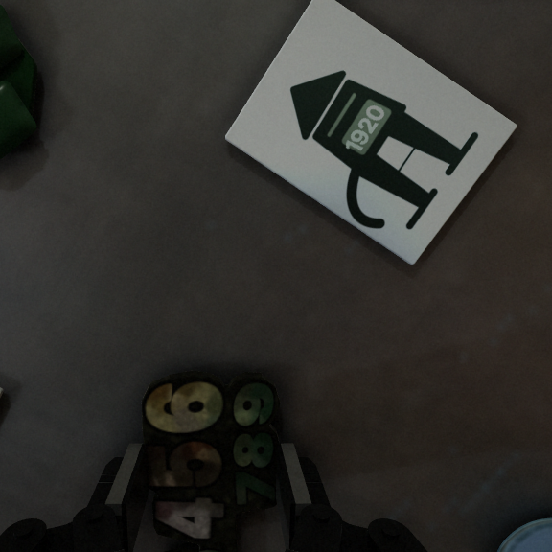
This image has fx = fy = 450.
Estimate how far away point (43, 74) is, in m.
0.15
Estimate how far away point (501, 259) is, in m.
0.16
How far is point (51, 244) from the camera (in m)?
0.16
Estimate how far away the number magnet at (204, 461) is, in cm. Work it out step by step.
Physical span: about 5.0 cm
Endpoints: (146, 461), (276, 461)
Span in the image = 276 - 146 = 130 px
Depth = focal length * physical span / span in the image = 450 * 5.0 / 130 = 17.3 cm
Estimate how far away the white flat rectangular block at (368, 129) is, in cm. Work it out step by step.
Physical span: about 8.0 cm
Endpoints: (271, 63), (465, 195)
Span in the image = sqrt((465 - 271)^2 + (195 - 63)^2) = 235 px
Depth = focal length * physical span / span in the image = 450 * 8.0 / 235 = 15.3 cm
